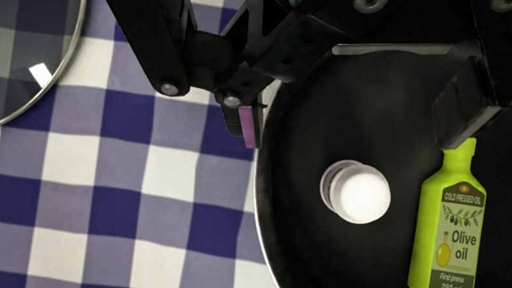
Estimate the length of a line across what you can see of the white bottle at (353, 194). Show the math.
Real size ≈ 3.8 cm
Edge pixels: (342, 217), (368, 165)
Size in the image = √((368 - 342)² + (217 - 165)²) = 58 px
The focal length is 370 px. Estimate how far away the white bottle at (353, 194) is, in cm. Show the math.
Depth = focal length · real size / size in the image = 370 · 3.8 / 58 = 24.2 cm
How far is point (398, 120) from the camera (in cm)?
29.1
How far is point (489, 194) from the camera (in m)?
0.287
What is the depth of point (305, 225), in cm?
29.5
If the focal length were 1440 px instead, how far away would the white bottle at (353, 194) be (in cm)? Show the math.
Depth = focal length · real size / size in the image = 1440 · 3.8 / 58 = 94.3 cm
